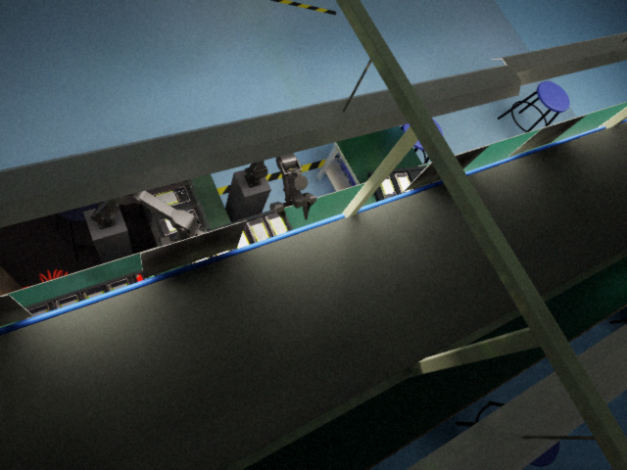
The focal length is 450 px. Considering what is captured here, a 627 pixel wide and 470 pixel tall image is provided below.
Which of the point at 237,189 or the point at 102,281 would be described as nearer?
the point at 102,281

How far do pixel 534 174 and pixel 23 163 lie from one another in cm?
274.3

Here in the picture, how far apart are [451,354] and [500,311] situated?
0.427 m

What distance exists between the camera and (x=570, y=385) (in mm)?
935

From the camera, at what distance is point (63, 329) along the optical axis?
1.175 m

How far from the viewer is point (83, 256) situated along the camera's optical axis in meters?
2.500

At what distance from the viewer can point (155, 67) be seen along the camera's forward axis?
3139mm

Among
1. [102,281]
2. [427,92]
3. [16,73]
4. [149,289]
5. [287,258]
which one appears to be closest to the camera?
[149,289]

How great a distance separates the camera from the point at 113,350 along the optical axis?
1189 mm

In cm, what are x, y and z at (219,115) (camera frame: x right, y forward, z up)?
(-65.7, 313.4, 84.2)

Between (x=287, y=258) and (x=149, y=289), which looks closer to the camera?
(x=149, y=289)

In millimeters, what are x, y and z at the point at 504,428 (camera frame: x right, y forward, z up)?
(485, 1135, -492)

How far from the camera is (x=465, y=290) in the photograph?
1.582 m

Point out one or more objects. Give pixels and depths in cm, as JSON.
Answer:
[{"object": "dark grey tray", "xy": [133, 280], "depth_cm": 183.4}]

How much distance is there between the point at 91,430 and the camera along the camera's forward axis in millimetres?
1105

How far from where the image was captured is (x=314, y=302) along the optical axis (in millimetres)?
1404

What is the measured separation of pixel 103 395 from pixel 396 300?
0.905 m

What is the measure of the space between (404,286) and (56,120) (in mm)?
2448
